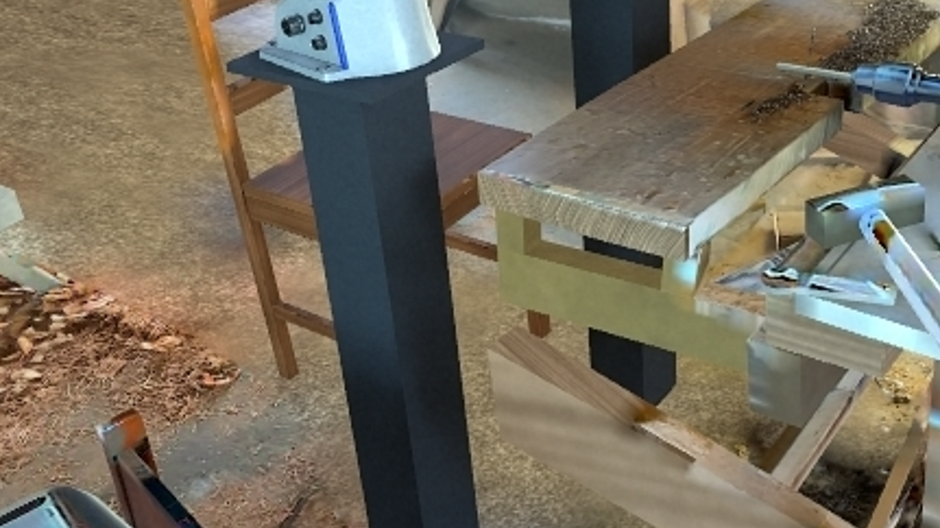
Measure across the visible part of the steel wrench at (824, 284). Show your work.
Real span ≈ 10.8 cm
Edge pixels: (761, 278), (895, 291)
Span in pixels = √((895 - 761)² + (291 - 278)²) = 135 px
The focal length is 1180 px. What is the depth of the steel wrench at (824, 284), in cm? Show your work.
Distance from the camera = focal length × real span / span in pixels = 1180 × 10.8 / 135 = 94.4 cm
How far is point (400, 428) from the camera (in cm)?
157.9
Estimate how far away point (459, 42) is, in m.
1.41
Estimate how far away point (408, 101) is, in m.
1.42
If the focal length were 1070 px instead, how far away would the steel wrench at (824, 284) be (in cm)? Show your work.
Distance from the camera = focal length × real span / span in pixels = 1070 × 10.8 / 135 = 85.6 cm
